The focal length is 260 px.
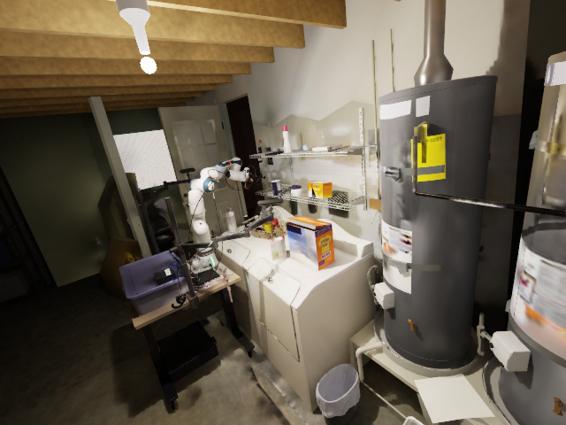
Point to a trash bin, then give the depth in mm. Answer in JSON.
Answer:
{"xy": [344, 386], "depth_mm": 1739}

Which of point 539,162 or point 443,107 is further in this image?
point 443,107

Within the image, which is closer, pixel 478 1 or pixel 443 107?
pixel 443 107

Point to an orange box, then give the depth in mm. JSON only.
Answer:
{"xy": [325, 189], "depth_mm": 2001}

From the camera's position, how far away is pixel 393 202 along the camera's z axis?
1.30 m

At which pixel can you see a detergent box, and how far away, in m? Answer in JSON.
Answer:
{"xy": [312, 242], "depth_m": 1.599}

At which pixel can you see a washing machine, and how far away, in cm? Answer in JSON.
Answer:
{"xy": [276, 306], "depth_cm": 167.8}

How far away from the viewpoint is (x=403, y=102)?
110.9 cm

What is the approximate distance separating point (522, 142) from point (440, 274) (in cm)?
72.7

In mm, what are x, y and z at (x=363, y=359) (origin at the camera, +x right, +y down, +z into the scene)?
(607, 1099, 1939)

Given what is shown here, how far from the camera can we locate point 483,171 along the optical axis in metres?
1.13

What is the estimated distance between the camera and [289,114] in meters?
2.44

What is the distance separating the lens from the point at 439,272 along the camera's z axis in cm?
125.8

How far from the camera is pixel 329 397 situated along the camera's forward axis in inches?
66.40

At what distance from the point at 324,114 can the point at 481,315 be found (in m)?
1.69

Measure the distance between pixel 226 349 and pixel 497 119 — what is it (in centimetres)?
254.0

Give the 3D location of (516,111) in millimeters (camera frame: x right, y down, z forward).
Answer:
(1114, -482, 1230)

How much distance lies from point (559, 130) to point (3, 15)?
2198 millimetres

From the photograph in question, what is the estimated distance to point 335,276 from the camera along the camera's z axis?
1.59m

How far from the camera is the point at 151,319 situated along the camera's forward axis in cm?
164.6

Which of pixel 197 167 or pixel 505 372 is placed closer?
pixel 505 372
